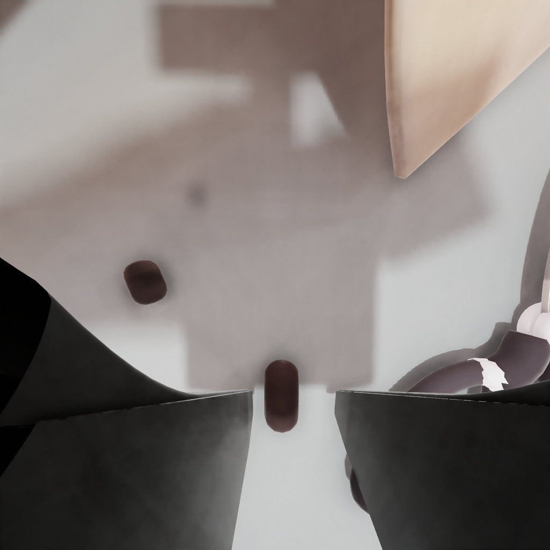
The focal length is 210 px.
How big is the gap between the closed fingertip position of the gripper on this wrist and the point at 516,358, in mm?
95

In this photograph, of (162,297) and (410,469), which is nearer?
(410,469)

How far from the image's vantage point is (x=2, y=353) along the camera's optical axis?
17 mm

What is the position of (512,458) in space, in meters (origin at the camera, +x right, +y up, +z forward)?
(0.027, -0.021, 0.024)

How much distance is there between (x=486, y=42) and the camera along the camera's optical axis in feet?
0.21

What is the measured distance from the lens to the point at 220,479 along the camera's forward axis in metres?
0.04

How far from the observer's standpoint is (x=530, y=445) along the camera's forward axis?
0.074 ft

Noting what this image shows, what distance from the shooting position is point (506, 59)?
72 mm

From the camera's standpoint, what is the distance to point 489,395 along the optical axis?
0.090 feet

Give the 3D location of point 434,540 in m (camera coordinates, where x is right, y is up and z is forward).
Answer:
(0.027, -0.045, 0.036)

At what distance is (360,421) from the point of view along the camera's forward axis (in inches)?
2.46

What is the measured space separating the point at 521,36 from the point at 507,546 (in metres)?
0.13

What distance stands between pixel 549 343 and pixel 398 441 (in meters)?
0.10

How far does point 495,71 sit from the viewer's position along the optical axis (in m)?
0.07

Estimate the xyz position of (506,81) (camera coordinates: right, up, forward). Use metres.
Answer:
(0.088, 0.073, 0.079)

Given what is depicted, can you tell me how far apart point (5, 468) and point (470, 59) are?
0.414 ft

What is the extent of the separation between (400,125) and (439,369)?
9.9 centimetres

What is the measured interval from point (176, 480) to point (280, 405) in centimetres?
6.6

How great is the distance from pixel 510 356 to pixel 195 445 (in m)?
0.13

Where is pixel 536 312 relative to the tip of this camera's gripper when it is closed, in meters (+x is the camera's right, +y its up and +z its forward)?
(0.107, 0.036, 0.004)

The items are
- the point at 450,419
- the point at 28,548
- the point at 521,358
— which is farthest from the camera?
the point at 521,358

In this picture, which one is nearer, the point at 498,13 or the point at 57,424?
the point at 57,424

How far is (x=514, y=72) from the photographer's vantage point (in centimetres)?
7.9

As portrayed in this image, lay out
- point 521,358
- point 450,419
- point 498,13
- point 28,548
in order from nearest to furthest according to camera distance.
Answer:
point 28,548, point 450,419, point 498,13, point 521,358

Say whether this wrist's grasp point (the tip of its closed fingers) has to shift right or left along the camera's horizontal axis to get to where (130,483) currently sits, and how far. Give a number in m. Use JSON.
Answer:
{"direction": "left", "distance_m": 0.020}

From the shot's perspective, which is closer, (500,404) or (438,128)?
(500,404)
